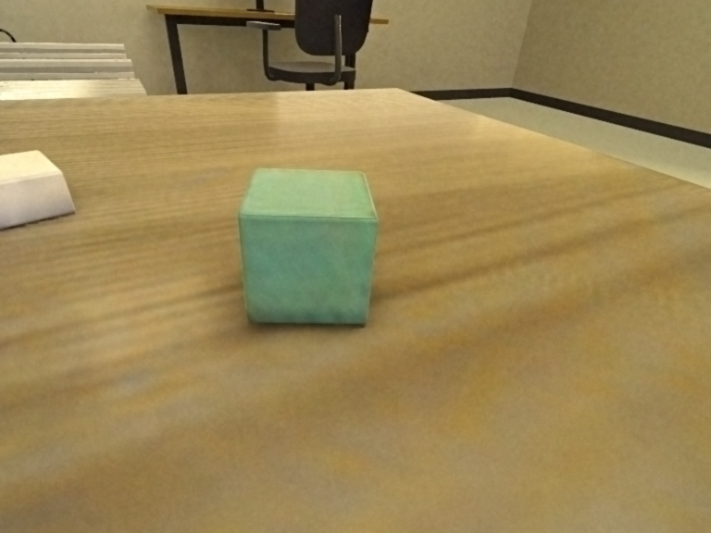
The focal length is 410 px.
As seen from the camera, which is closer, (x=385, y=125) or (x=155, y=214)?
(x=155, y=214)

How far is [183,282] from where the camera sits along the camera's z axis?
11.5 centimetres

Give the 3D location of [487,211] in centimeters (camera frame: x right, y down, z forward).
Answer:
(5.4, -2.3, 16.8)

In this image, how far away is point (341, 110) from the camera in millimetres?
317

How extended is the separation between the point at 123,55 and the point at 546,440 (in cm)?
82.9

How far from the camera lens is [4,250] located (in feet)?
0.407

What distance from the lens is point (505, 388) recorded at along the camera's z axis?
0.088 metres

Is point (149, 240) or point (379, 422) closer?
point (379, 422)

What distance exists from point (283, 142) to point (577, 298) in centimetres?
17.8

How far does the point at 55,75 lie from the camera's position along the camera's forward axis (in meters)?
0.491

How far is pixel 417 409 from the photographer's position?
0.082 meters

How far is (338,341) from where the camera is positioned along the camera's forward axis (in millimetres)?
98

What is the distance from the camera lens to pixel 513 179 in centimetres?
20.3

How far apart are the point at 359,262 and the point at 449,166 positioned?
0.142 metres

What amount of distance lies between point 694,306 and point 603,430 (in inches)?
2.57

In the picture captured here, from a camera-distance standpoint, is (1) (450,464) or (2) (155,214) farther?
(2) (155,214)

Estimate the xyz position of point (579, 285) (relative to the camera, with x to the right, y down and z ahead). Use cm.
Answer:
(6.8, 0.6, 12.4)
